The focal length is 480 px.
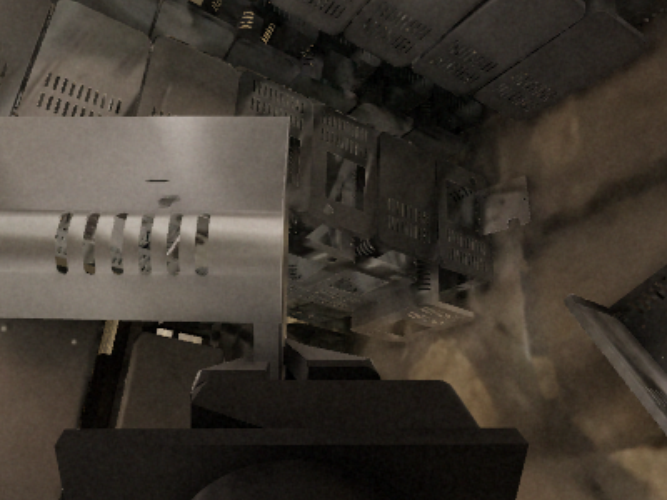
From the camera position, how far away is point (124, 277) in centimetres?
13.4

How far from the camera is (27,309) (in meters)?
0.136

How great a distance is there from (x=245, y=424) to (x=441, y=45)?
0.682 metres

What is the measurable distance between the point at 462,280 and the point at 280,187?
710 mm

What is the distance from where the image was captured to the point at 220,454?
0.098 metres

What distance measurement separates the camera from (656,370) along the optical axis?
1.789 feet

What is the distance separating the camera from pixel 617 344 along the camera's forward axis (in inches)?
21.45

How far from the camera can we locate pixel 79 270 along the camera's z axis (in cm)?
13.2

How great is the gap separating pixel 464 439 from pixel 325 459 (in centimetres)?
3.1

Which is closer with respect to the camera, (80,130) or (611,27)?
(80,130)

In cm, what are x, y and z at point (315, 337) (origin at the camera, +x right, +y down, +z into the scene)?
(-3.9, 18.1, 97.2)

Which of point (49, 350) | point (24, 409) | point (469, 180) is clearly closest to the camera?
point (24, 409)

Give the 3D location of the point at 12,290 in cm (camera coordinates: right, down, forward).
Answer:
(-9.6, 1.2, 13.3)

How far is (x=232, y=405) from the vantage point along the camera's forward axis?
117 millimetres

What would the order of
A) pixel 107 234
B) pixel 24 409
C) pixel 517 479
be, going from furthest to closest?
pixel 24 409, pixel 107 234, pixel 517 479

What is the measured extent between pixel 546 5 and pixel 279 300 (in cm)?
63.4

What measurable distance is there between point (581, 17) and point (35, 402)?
0.854 metres

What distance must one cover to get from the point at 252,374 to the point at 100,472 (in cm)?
4.5

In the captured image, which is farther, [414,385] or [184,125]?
[184,125]

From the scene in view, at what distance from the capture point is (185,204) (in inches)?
5.77

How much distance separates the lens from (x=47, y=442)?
60.1cm

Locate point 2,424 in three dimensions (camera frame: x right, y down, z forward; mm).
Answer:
(-447, 235, 579)

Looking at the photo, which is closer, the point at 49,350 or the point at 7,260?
the point at 7,260
